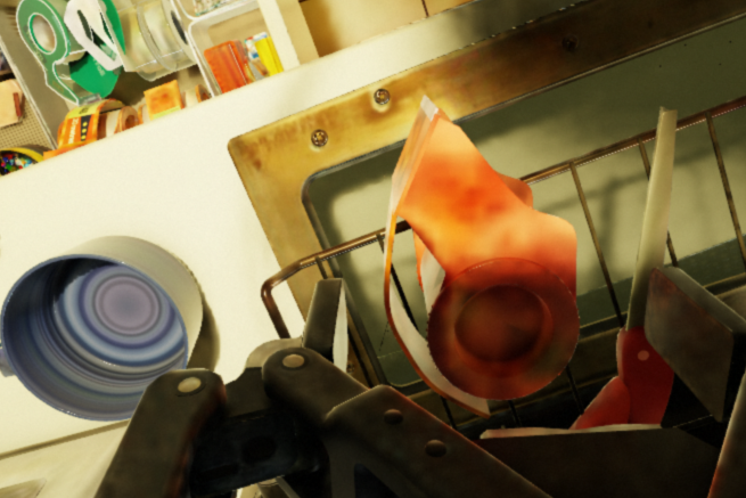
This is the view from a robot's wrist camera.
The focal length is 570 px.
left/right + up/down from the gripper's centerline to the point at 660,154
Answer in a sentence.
Depth aside, aligning with the point at 660,154 needs a move of 7.3 cm to the right and 2.7 cm up.
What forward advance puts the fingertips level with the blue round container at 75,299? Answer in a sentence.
In the gripper's forward direction, the gap from the tips to the blue round container measures 18.9 cm.
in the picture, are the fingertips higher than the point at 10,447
Yes.
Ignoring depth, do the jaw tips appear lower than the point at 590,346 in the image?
No.
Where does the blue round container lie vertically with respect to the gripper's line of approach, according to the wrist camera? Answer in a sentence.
To bring the jaws onto the blue round container vertically in the wrist view, the gripper should travel 9.7 cm down.
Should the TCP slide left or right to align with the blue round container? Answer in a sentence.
With respect to the fingers, the blue round container is located on the left.
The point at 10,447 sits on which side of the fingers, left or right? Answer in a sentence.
For alignment with the point at 10,447, the direction of travel is left.
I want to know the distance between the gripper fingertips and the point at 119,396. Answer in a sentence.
Distance from the claw tips to the point at 119,396 is estimated at 29.4 cm.
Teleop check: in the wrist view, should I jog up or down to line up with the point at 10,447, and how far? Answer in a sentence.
Looking through the wrist camera, the vertical separation between the gripper's forward line and the point at 10,447 is 21.4 cm down.
